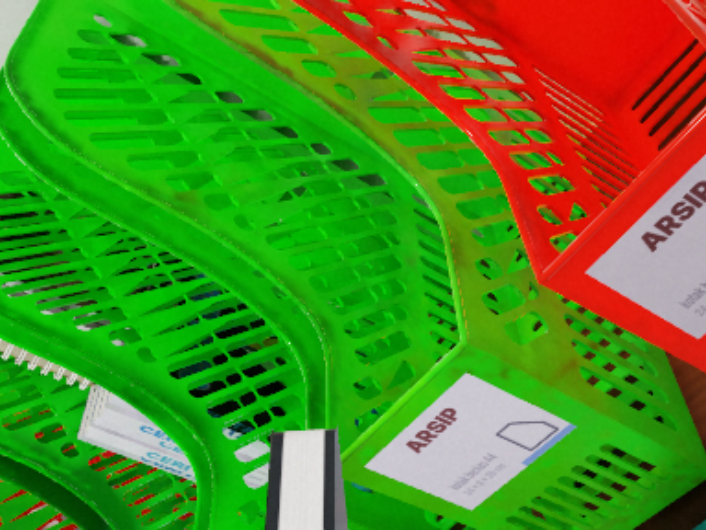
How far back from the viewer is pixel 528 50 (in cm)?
48.3

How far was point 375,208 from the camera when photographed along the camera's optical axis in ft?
1.603

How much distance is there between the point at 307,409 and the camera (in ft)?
1.221

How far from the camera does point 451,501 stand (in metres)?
0.347

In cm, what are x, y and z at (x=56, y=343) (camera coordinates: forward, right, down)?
(42.4, -13.9, 3.7)

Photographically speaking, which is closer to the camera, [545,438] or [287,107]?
[545,438]

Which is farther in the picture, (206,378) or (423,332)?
(206,378)

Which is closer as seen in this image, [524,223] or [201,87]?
[524,223]

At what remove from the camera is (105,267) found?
0.477 metres

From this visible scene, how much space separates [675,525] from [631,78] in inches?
10.11

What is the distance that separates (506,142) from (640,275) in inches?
7.31

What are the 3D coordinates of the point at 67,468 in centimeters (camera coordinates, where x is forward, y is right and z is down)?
(49.7, -15.7, 11.1)

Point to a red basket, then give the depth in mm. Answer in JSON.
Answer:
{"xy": [688, 254], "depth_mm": 267}

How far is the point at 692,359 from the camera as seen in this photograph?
0.968 feet

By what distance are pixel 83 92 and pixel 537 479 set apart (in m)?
0.270

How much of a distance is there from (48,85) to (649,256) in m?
0.263

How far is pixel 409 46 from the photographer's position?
0.361 m

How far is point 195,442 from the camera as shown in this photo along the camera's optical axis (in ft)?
1.492
